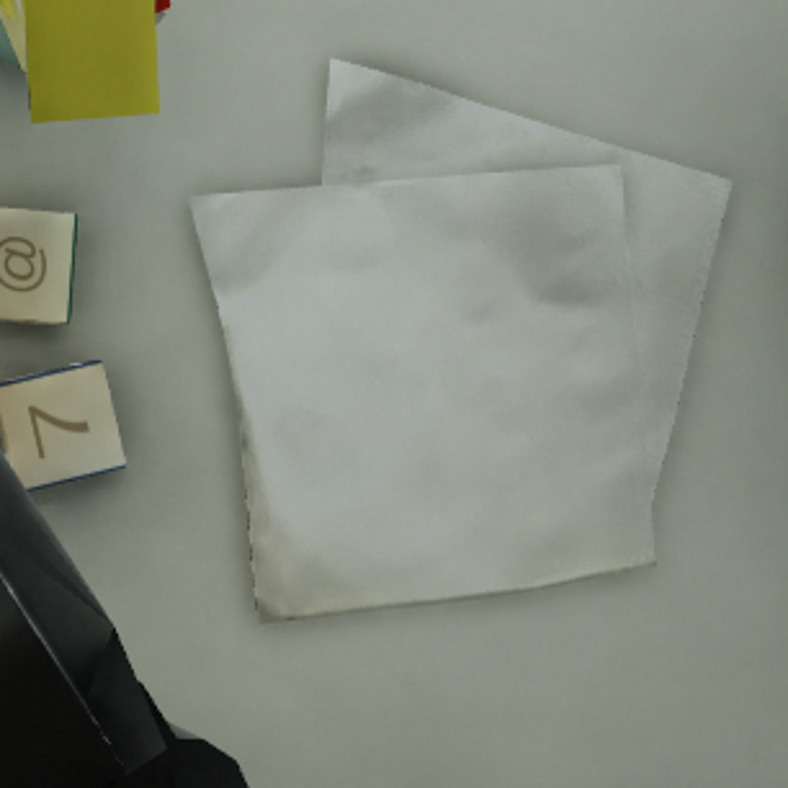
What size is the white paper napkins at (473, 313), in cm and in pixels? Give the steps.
Real size: about 14.5 cm
Edges: (448, 93), (505, 594)
Size in pixels = sqrt((505 - 448)^2 + (594 - 93)^2) = 504 px
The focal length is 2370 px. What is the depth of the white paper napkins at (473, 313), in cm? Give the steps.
Depth = focal length * real size / size in pixels = 2370 * 14.5 / 504 = 68.2 cm
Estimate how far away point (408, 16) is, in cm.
69.2
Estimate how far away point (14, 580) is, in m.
0.392
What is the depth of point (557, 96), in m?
0.695
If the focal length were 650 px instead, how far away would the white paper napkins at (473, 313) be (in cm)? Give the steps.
Depth = focal length * real size / size in pixels = 650 * 14.5 / 504 = 18.7 cm
